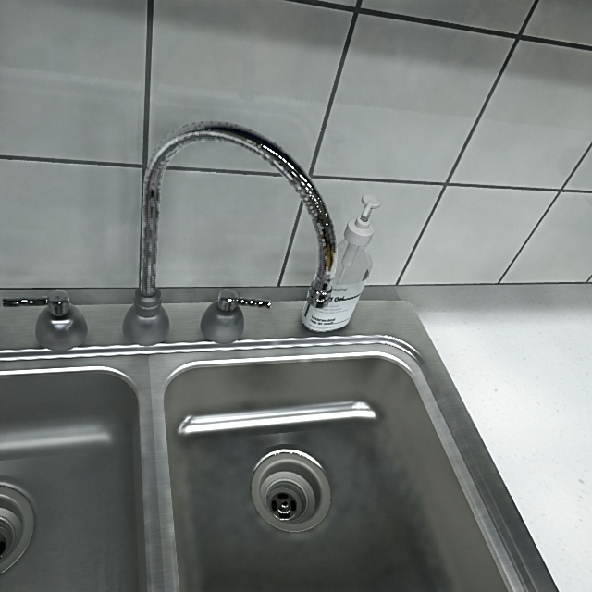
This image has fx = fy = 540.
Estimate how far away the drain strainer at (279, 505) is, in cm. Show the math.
True size ~ 4.1 cm
Edges: (270, 505), (297, 505)
Size in pixels = 297 - 270 = 27 px
Distance from the camera = focal length * true size / size in pixels = 540 * 4.1 / 27 = 82.0 cm
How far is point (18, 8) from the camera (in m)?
0.480
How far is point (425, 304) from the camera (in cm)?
87.8
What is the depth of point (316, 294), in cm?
52.3
